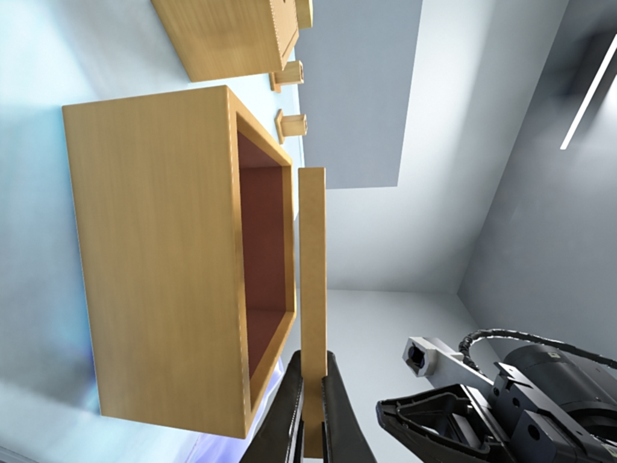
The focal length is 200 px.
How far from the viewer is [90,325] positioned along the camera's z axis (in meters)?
0.104

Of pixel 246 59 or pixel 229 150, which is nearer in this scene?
pixel 229 150

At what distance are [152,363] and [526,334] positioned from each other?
40.6 centimetres

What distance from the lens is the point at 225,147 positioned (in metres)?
0.084

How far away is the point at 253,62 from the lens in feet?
0.535

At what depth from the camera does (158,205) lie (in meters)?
0.091

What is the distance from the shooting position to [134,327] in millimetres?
100

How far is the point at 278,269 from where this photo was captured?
20.3 cm

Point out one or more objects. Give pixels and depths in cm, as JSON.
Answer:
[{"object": "wooden box", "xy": [158, 201], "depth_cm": 9.1}]

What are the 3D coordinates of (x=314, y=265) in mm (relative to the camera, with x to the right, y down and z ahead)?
(2, 12, 68)

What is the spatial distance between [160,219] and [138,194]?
15 mm

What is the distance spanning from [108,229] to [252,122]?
87 mm

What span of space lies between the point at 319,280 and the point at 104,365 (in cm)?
12.8

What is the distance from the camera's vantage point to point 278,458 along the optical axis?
0.046 meters

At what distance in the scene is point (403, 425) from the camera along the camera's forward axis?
140 millimetres

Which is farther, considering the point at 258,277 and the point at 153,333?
the point at 258,277

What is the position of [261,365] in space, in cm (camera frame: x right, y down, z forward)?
(-3.1, 8.9, 13.4)
